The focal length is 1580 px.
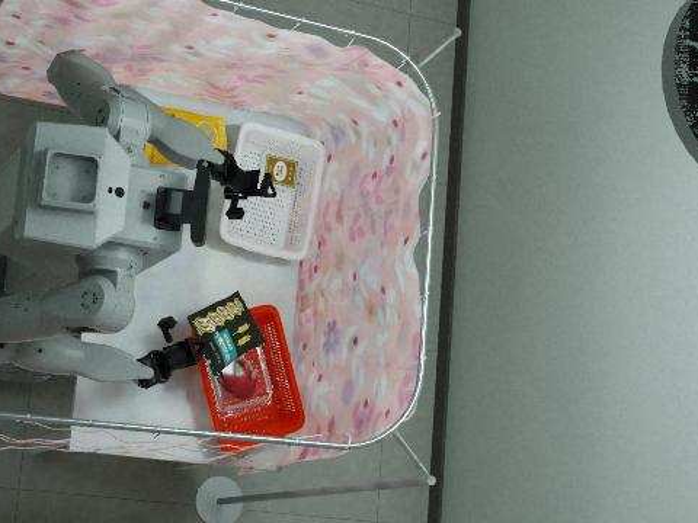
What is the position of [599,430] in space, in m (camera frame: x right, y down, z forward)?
(0.712, 0.481, 4.483)

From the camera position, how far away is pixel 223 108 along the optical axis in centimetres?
449.1

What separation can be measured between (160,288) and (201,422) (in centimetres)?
38.0

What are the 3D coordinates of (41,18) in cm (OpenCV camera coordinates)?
(-76.2, -60.3, 394.0)

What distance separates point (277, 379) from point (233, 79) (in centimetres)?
83.7

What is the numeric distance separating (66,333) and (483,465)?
185.7 cm

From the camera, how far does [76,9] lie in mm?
3832

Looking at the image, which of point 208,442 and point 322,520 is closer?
point 208,442

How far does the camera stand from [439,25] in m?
5.71

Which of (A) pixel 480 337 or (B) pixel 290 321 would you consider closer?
(B) pixel 290 321

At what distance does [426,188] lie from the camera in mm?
5570

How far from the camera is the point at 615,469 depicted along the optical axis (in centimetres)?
437.9

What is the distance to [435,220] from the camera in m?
5.56

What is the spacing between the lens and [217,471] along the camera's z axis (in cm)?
507.9

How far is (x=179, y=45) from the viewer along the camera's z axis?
4.00 meters

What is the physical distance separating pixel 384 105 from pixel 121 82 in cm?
75.5

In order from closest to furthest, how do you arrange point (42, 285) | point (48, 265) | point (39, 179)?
point (39, 179)
point (48, 265)
point (42, 285)
